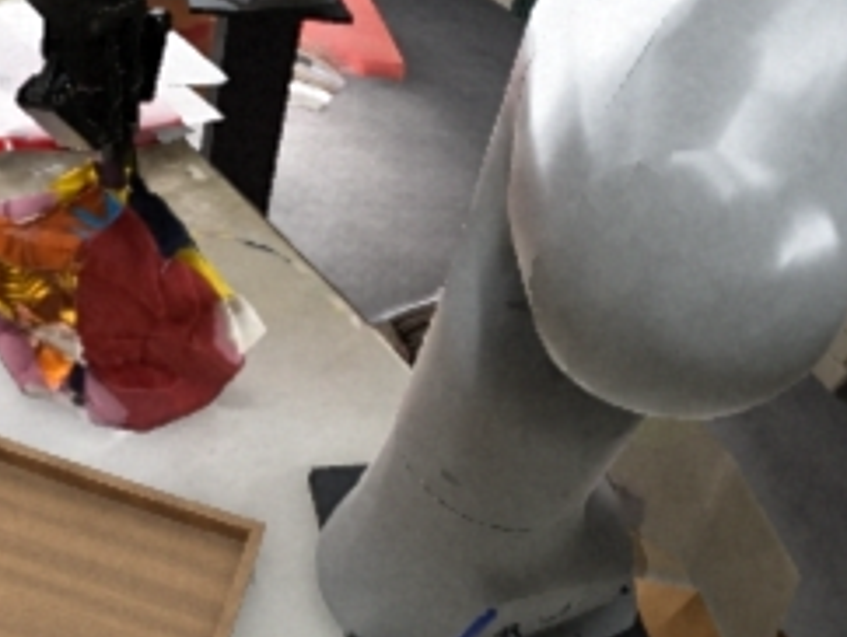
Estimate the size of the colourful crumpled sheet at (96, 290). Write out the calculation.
Actual size ≈ 18.0 cm
Endpoints: (34, 196), (181, 418)
Apparent size = √((181 - 34)² + (418 - 196)²) = 266 px
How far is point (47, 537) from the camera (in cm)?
48.9
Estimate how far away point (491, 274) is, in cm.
34.6
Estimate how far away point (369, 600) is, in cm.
46.1
